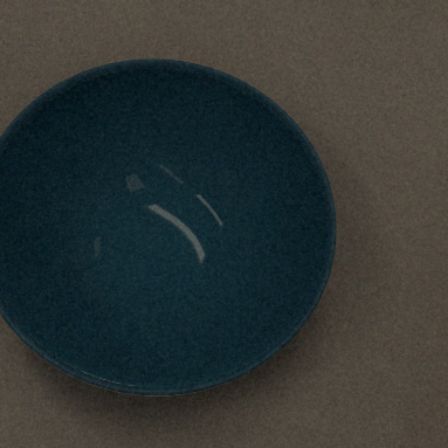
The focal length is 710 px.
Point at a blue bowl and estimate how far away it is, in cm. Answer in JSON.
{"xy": [163, 204], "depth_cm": 35.1}
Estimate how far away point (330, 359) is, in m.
0.346
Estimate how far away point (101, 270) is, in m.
0.338
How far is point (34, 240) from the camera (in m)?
0.319
